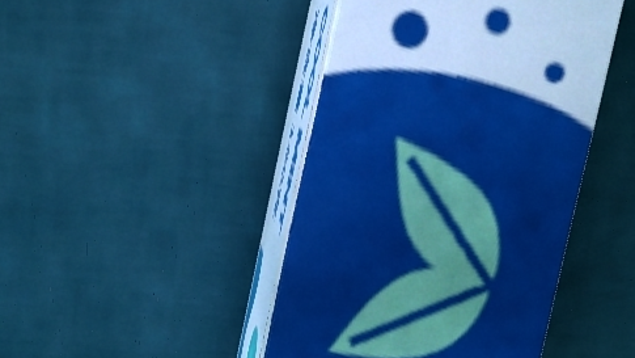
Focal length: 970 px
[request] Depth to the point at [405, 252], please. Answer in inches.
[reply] 7.2 inches.
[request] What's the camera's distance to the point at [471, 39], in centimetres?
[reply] 18.1 centimetres.
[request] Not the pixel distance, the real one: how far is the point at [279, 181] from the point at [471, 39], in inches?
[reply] 2.2 inches.
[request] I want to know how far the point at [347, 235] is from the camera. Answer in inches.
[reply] 7.2 inches.
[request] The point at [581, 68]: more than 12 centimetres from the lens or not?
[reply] Yes.
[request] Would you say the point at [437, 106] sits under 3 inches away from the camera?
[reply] No.
